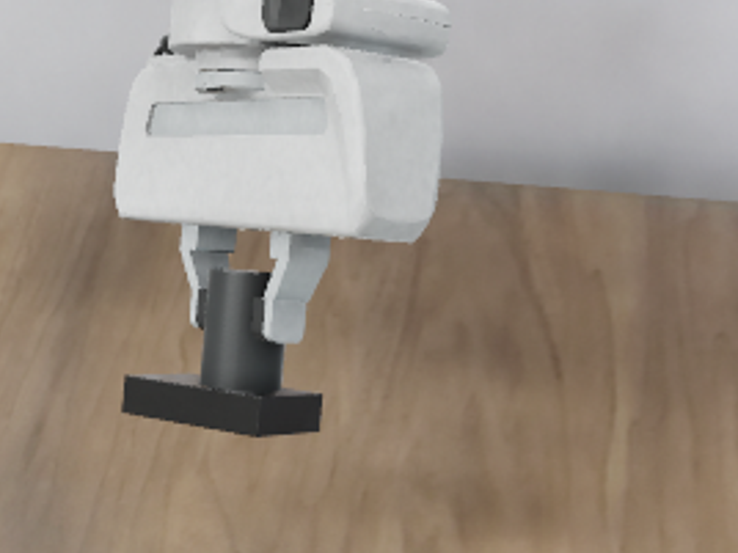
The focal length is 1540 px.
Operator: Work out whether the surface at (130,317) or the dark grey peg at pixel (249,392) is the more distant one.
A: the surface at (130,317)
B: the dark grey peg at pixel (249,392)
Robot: A
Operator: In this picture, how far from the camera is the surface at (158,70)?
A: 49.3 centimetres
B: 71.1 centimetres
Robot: B
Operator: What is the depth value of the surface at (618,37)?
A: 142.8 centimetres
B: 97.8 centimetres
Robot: B
